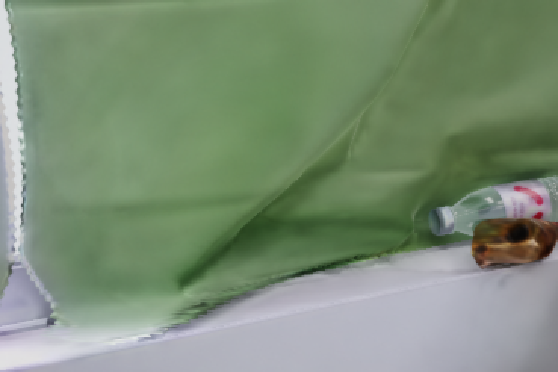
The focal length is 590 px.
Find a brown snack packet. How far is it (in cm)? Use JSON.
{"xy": [533, 244], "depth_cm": 59.4}
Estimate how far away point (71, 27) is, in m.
0.48
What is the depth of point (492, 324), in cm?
60.1
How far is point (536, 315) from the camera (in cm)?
61.4
